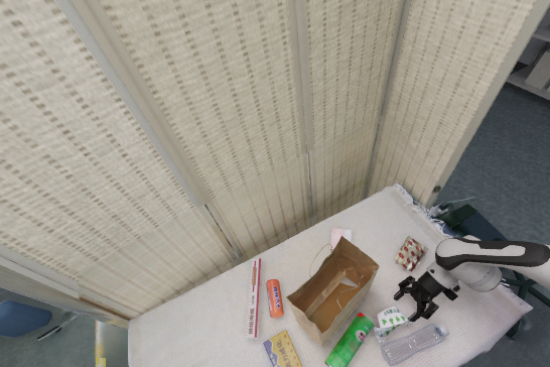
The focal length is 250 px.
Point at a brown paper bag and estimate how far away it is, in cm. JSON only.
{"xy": [329, 299], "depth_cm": 98.2}
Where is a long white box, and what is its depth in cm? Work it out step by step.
Pixel: (254, 329)
Edges: (252, 339), (256, 259)
Apparent size = √((256 − 252)² + (339 − 259)²) = 80 px
Real size ≈ 30.7 cm
Distance from the camera = focal length × real size ÷ apparent size = 250 × 30.7 ÷ 80 = 95.9 cm
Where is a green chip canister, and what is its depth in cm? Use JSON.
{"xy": [344, 346], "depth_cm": 83.3}
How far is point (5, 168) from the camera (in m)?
0.505
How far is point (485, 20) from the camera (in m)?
0.742
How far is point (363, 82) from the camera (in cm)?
102.9
